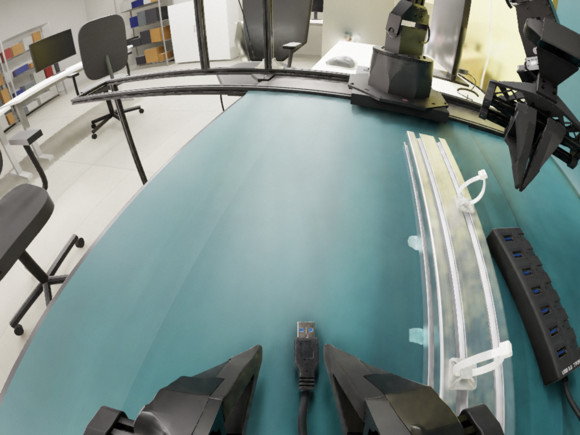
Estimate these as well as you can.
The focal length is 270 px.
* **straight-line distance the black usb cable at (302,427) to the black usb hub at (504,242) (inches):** 9.4
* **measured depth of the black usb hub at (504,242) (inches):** 8.1
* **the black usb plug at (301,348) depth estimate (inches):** 6.3
